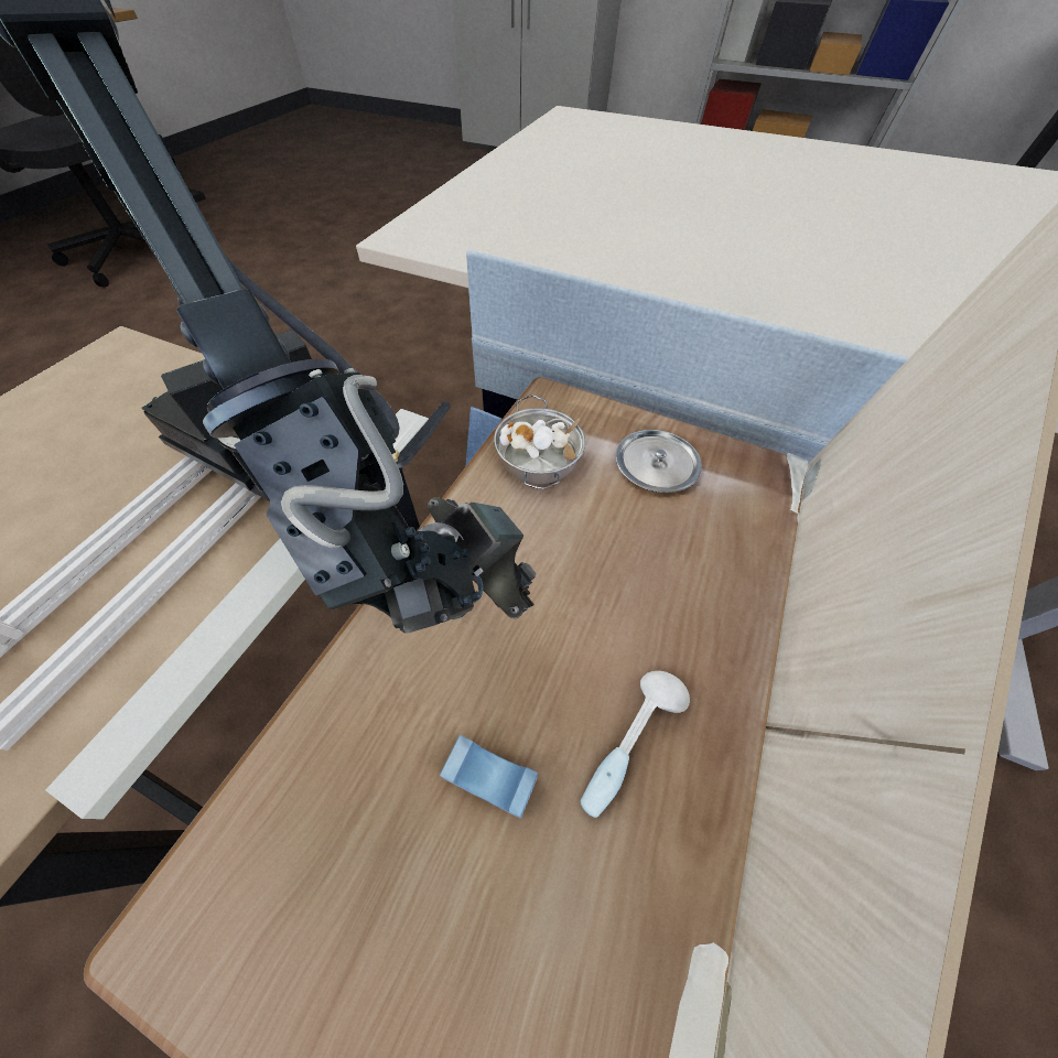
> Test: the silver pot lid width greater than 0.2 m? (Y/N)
N
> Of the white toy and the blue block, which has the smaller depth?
the blue block
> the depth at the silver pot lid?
0.506 m
